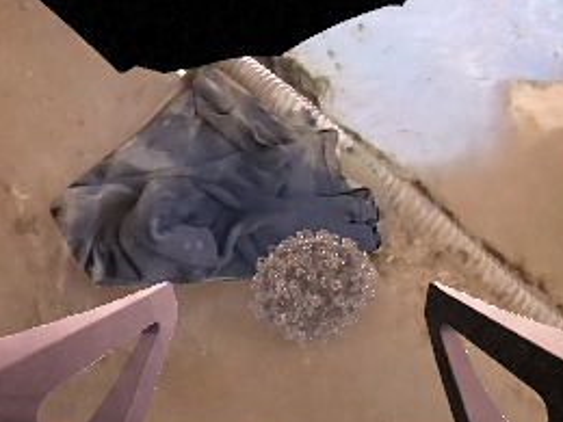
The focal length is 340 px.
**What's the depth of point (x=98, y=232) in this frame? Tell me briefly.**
That's 22.9 cm.

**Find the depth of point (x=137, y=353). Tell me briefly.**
It's roughly 10.9 cm from the lens.

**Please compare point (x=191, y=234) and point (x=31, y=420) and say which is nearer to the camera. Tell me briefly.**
point (x=31, y=420)

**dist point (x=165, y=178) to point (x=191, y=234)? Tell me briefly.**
I get 4.3 cm.

